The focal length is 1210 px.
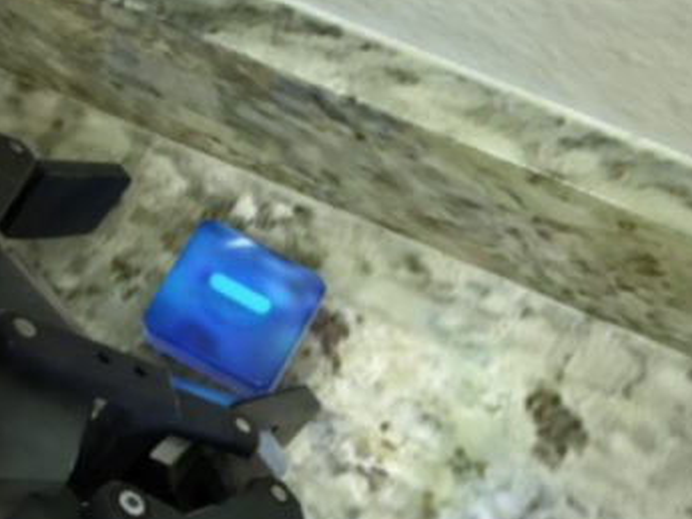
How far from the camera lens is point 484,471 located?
0.35 metres

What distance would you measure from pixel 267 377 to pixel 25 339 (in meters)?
0.12

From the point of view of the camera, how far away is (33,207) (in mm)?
299

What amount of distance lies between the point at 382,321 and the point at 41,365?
0.496 ft

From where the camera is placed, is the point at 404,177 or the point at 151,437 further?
the point at 404,177

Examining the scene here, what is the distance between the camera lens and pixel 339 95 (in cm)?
30.0

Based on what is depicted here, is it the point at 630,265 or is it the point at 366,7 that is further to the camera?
the point at 630,265

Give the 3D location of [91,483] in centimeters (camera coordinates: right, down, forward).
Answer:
(-5.4, 4.8, 25.1)

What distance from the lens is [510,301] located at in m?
0.37

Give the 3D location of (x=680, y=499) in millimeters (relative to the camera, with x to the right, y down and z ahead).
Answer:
(97, 70, 355)

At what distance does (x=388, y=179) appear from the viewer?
335 mm

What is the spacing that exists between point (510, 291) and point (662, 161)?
79 mm

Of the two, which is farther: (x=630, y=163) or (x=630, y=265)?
(x=630, y=265)

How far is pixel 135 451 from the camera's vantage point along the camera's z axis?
24.9cm

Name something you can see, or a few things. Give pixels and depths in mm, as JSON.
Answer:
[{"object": "blue floss case", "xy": [259, 317], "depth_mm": 338}]

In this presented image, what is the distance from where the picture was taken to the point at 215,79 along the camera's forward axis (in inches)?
12.53

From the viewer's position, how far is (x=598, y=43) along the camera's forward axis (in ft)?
0.90

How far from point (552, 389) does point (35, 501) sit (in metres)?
0.19
